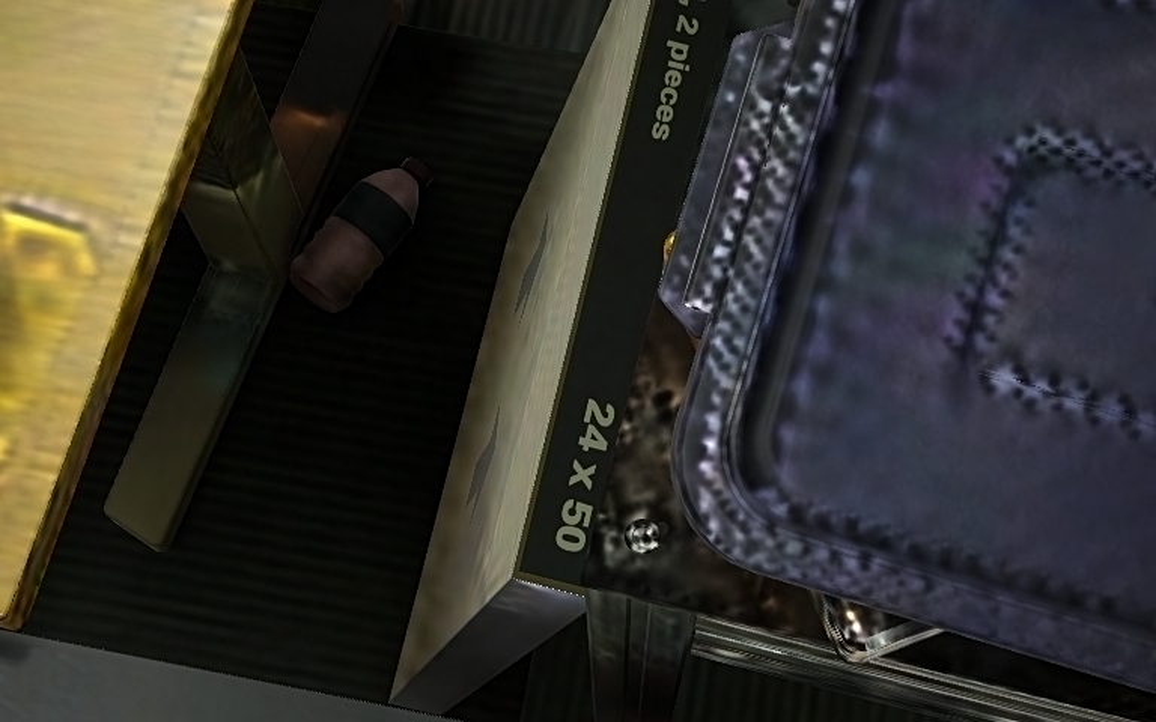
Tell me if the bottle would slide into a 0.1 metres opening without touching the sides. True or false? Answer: True.
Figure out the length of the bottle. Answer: Around 0.15 metres.
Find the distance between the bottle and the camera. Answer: Around 1.54 metres.
